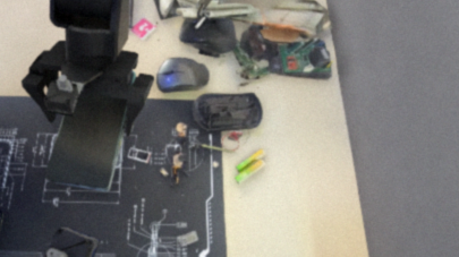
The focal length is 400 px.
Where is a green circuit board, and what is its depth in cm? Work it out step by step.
Pixel: (307, 54)
Edge pixels: (282, 63), (327, 54)
Apparent size = √((327 - 282)² + (63 - 54)²) = 46 px
Actual size ≈ 6.4 cm
Depth = focal length × actual size / apparent size = 400 × 6.4 / 46 = 55.7 cm
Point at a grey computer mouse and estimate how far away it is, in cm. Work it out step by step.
Pixel: (187, 79)
Edge pixels: (156, 76), (209, 71)
Apparent size = √((209 - 156)² + (76 - 71)²) = 53 px
Actual size ≈ 7.6 cm
Depth = focal length × actual size / apparent size = 400 × 7.6 / 53 = 57.4 cm
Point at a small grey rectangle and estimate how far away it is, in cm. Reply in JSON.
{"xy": [186, 238], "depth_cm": 49.1}
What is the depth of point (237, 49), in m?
0.61
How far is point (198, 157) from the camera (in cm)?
53.7
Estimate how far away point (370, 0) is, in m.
0.51
